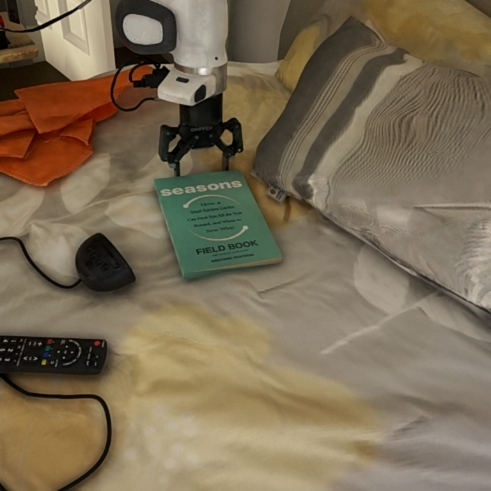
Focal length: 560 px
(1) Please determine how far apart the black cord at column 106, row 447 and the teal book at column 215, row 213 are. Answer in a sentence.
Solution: I'd say 43.4 centimeters.
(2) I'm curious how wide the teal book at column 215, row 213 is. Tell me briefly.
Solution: Maybe 16.4 centimeters.
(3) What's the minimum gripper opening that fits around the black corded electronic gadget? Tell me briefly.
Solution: Maybe 7.0 centimeters.
